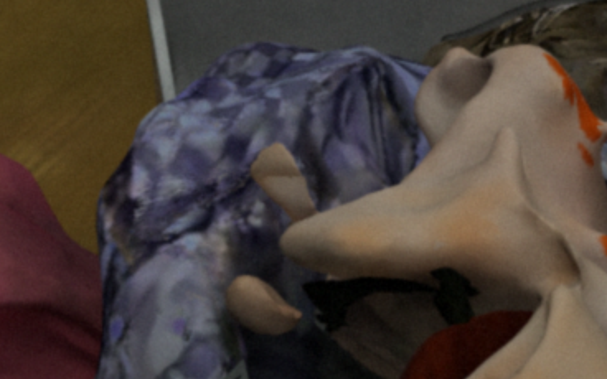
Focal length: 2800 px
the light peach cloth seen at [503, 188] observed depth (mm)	971
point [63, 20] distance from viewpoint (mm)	1346
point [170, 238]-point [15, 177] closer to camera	point [170, 238]
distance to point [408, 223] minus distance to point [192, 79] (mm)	-333
